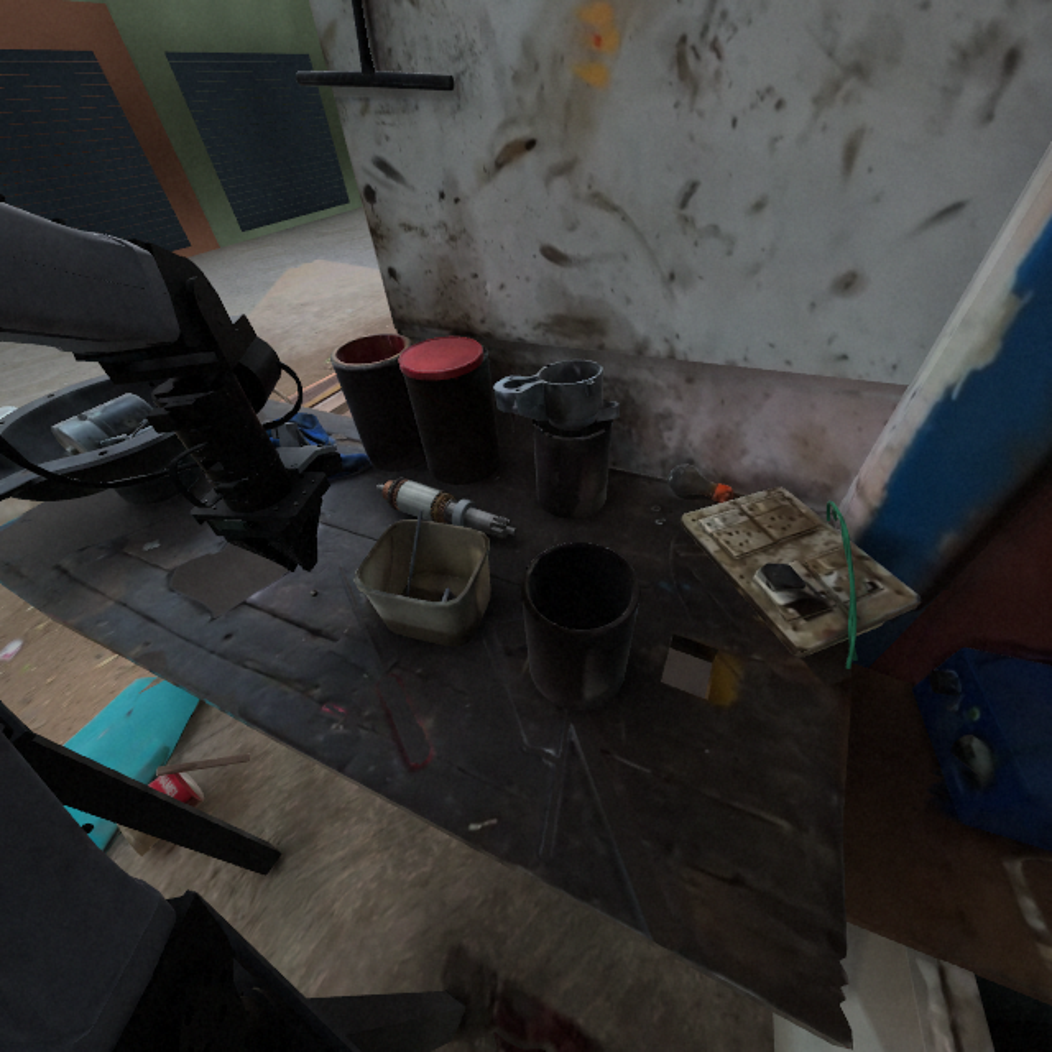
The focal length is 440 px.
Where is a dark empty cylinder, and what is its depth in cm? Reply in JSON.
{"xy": [590, 632], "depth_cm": 32.0}
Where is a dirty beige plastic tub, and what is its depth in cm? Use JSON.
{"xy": [464, 561], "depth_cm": 50.0}
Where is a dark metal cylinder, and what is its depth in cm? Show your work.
Pixel: (584, 470)
Edge pixels: (535, 469), (607, 469)
Span in pixels = 607 − 535 = 72 px
Physical span ≈ 8.9 cm
Distance from the camera = focal length × physical span / span in pixels = 440 × 8.9 / 72 = 54.4 cm
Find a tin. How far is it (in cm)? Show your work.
Pixel: (457, 439)
Edge pixels: (419, 428), (494, 408)
Span in pixels = √((494 − 419)² + (428 − 408)²) = 78 px
Physical span ≈ 10.6 cm
Distance from the camera = focal length × physical span / span in pixels = 440 × 10.6 / 78 = 59.8 cm
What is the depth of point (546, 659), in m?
0.361
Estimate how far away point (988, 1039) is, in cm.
41.2
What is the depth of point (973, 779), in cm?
50.1
